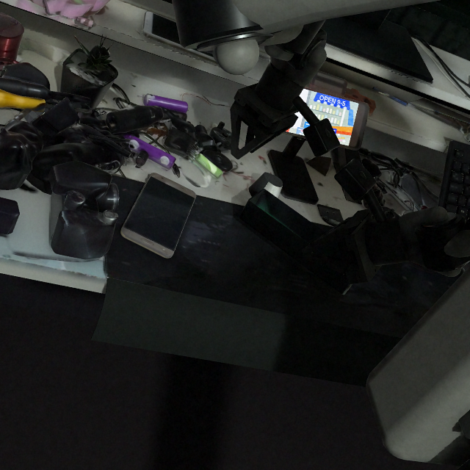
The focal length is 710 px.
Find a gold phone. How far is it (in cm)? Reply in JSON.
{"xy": [159, 217], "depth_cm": 93.2}
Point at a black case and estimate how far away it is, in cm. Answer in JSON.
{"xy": [292, 241], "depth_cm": 96.2}
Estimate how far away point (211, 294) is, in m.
0.886
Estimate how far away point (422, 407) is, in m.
0.595
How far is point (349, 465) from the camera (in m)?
1.783
